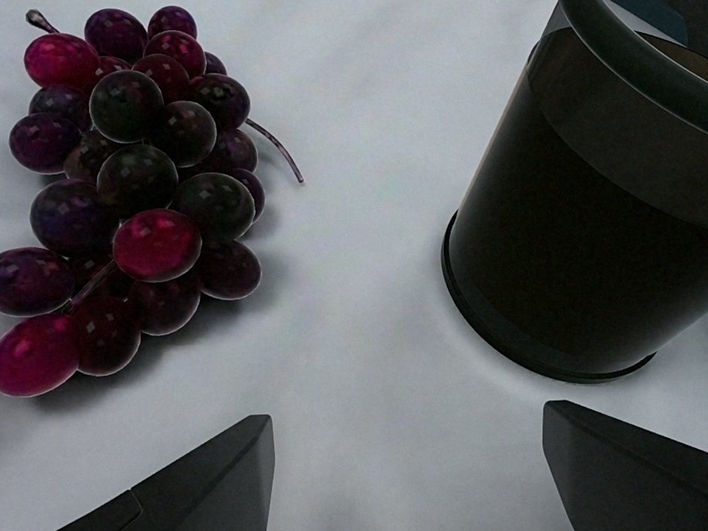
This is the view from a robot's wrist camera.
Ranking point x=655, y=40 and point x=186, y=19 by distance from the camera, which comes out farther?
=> point x=186, y=19
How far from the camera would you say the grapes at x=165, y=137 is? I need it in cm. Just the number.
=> 15.9
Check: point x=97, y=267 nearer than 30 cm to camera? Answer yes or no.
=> yes
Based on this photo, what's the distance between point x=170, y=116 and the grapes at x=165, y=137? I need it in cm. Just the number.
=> 0.6
